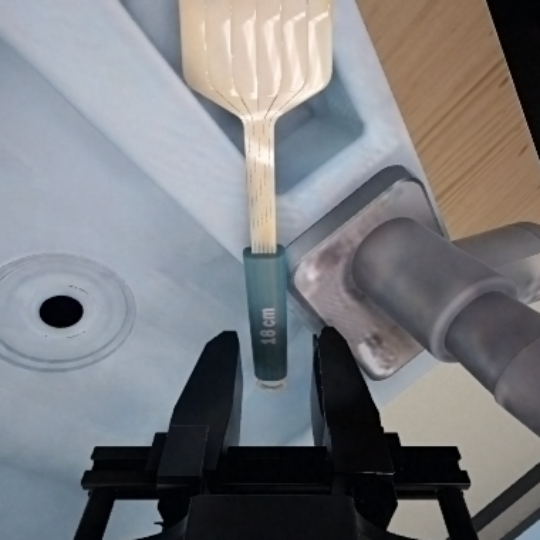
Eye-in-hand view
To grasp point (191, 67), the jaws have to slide left.
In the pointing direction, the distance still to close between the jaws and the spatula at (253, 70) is 1.8 centimetres.
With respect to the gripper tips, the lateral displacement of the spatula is 0.5 centimetres left.
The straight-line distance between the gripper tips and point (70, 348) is 11.6 centimetres.
